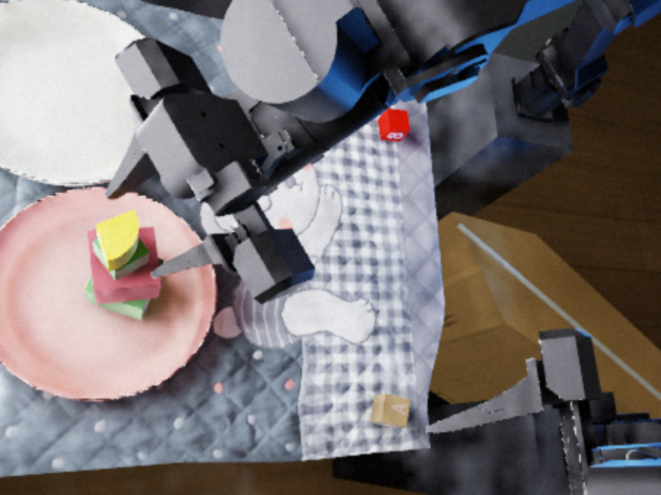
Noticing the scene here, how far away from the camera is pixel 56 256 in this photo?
54.0cm

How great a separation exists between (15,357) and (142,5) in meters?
0.40

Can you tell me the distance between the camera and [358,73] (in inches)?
11.75

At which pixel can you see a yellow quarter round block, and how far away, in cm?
(117, 247), 40.6 cm

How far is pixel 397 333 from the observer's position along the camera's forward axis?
0.64 metres

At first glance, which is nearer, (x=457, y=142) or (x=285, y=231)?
(x=285, y=231)

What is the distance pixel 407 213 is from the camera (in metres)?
0.69

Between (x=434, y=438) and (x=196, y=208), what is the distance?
546mm

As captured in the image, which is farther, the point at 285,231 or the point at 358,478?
the point at 358,478

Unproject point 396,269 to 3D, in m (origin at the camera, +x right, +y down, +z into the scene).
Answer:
(0.079, 0.027, 0.664)

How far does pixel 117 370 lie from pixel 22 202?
0.18 metres

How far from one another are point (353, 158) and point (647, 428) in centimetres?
44.3

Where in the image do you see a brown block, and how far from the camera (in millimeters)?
(399, 408), 579 millimeters

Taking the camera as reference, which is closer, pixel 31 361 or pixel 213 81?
pixel 31 361

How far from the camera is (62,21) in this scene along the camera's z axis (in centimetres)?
60.5

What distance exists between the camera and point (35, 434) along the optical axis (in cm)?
49.5

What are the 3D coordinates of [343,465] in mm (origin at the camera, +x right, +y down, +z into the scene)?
(31, 496, 1249)

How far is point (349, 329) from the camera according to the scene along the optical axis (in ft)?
2.04

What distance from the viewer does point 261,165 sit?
34.9 centimetres
